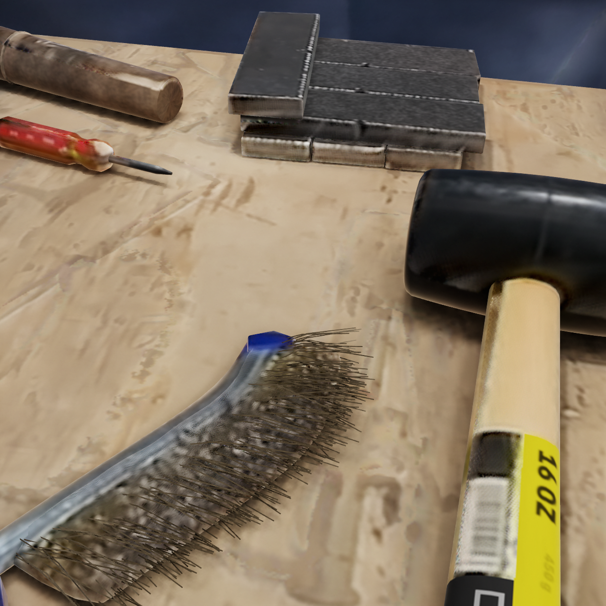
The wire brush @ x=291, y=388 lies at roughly 29 cm from the camera.
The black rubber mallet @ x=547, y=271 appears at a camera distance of 31 cm.
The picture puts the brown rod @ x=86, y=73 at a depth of 50 cm.
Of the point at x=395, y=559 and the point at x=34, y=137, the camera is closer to the point at x=395, y=559.
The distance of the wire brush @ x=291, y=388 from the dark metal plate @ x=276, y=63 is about 26 cm.
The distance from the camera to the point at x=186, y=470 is 26 cm.
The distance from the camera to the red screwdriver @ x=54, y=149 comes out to 45 cm.
